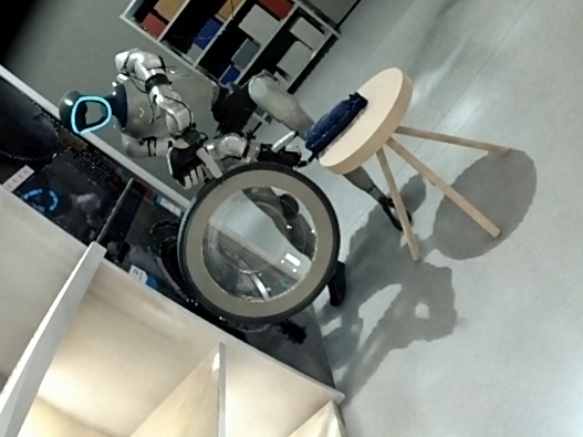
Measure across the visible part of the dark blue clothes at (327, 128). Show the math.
Physical span ~ 21.4 cm
Endpoints: (307, 149), (361, 95)
Apparent span = sqrt((361 - 307)**2 + (149 - 95)**2) = 76 px
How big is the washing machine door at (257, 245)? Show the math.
Physical span ~ 45.4 cm
Endpoints: (221, 318), (295, 170)
Apparent span = sqrt((295 - 221)**2 + (318 - 170)**2) = 165 px
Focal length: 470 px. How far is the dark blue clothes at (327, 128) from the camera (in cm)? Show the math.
Depth = focal length * physical span / apparent span = 470 * 21.4 / 76 = 132.3 cm
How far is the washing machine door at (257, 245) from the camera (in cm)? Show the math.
Depth = focal length * physical span / apparent span = 470 * 45.4 / 165 = 129.3 cm
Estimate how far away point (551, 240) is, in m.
0.995
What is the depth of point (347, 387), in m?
1.298
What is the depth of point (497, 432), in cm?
79.3
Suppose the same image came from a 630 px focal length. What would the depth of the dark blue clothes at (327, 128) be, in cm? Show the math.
Depth = focal length * physical span / apparent span = 630 * 21.4 / 76 = 177.4 cm
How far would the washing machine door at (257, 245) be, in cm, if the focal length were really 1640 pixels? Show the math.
Depth = focal length * physical span / apparent span = 1640 * 45.4 / 165 = 451.2 cm
